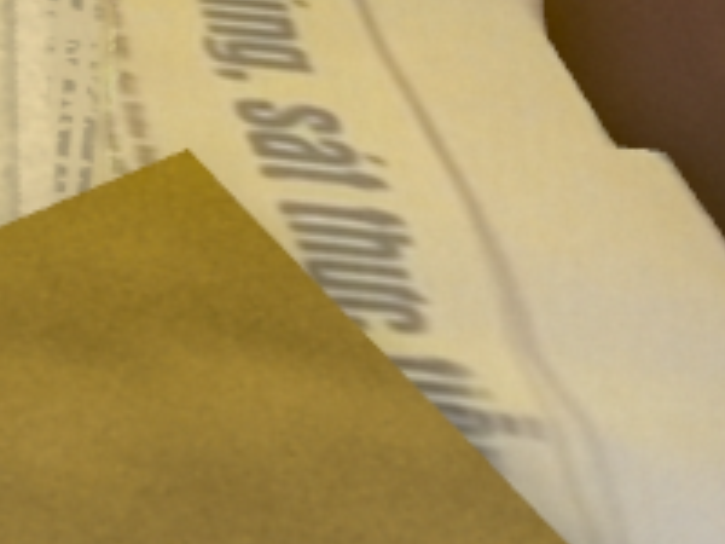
For this image, determine the depth of the spot at (273, 328). (Unit: m) Just the number.
=> 0.304
What margin of depth does the spot at (480, 110) have over the spot at (708, 531) (m)? Just the number.
=> 0.047
From this vantage point, how far off is the spot at (592, 230) (m)? Just the number.
=> 0.334
In three-dimensional space, how far apart are the spot at (273, 328) and the spot at (592, 230) (m)? Just the number.
=> 0.056
For this image, determine the depth of the spot at (85, 70). (Unit: m) Just the number.
=> 0.333
The spot at (309, 132) is how far from the camera (m)? Just the number.
=> 0.334
Work out how far the spot at (164, 349) is from the camera's viewpoint. (Unit: m) Just the number.
=> 0.299
